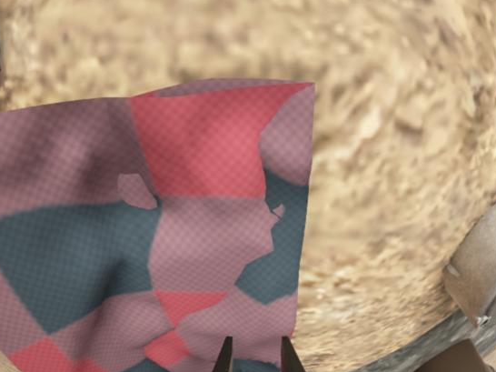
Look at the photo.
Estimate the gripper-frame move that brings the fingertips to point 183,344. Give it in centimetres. 4.4 left, 1.5 down, 2.3 forward
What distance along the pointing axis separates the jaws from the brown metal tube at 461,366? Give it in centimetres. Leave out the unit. 7.1
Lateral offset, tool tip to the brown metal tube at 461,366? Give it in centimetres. 27.3 right
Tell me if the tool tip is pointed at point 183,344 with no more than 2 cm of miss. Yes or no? No.
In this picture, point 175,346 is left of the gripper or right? left
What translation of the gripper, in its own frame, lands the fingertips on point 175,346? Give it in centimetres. 5.0 left, 1.9 down, 2.5 forward
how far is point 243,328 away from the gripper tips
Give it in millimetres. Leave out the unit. 16
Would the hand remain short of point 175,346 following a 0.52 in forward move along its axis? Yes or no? Yes.
